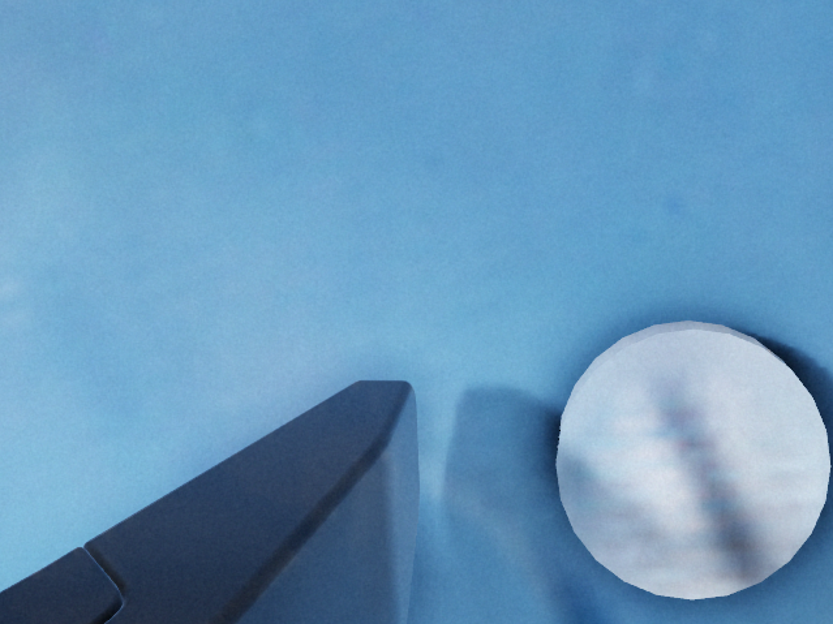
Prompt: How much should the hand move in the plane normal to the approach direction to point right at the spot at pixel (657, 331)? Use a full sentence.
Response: To line the gripper up with the spot at pixel (657, 331), it should move 0.2 centimetres left and 0.7 centimetres up.

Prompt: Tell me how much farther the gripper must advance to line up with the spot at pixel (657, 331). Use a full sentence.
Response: The axial distance from the jaws to the spot at pixel (657, 331) is 0.6 centimetres.

